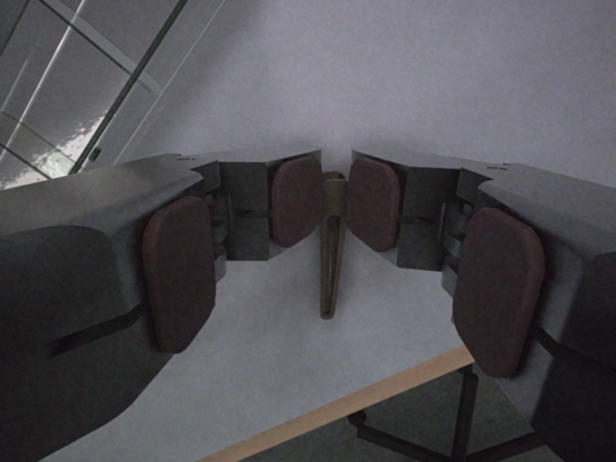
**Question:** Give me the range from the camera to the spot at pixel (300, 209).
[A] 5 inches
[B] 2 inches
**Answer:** [A] 5 inches

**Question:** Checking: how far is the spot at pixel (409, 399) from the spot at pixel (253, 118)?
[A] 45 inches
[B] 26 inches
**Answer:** [A] 45 inches

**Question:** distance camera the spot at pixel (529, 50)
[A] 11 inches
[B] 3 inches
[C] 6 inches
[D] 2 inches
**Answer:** [C] 6 inches

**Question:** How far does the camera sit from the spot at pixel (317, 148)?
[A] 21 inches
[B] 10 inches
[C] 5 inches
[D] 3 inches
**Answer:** [C] 5 inches

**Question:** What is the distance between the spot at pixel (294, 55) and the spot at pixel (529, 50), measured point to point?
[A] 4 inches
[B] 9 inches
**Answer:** [A] 4 inches

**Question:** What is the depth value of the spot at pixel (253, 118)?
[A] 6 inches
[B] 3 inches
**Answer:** [A] 6 inches

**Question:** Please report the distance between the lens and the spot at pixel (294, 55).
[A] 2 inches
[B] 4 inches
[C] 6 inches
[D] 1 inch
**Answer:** [C] 6 inches

